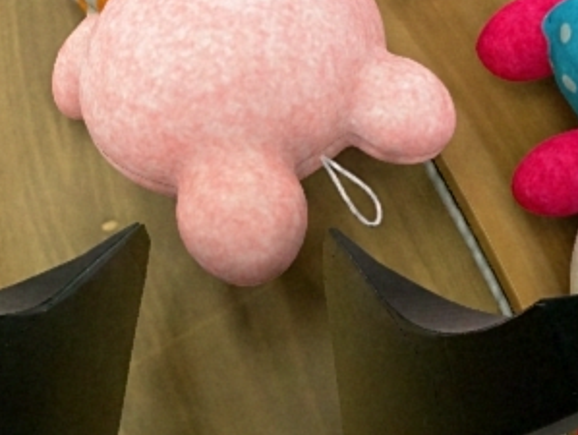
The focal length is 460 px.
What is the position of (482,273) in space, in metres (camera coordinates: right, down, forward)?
(0.077, 0.024, 0.174)

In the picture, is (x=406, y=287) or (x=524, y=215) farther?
(x=524, y=215)

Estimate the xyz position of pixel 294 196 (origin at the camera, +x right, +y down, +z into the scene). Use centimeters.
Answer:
(0.2, -0.6, 12.2)

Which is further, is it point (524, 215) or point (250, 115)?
point (524, 215)

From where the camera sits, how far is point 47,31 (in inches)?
7.96

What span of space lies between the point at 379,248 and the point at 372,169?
0.03 meters

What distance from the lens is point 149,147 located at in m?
0.12

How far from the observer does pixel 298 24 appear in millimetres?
117

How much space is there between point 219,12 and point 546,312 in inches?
4.17

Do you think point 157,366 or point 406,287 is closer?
point 406,287

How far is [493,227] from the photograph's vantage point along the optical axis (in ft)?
0.54

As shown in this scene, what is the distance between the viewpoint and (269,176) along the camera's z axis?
4.71 inches

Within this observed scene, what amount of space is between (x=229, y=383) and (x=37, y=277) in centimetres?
9.5

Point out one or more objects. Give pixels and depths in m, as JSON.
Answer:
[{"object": "pink stuffed toy", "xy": [223, 91], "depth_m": 0.114}, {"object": "wooden shelf", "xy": [476, 149], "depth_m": 0.172}]

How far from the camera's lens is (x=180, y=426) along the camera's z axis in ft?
0.52

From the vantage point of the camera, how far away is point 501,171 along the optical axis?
17.0cm

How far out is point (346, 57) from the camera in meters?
0.12

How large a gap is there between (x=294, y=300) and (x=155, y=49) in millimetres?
104
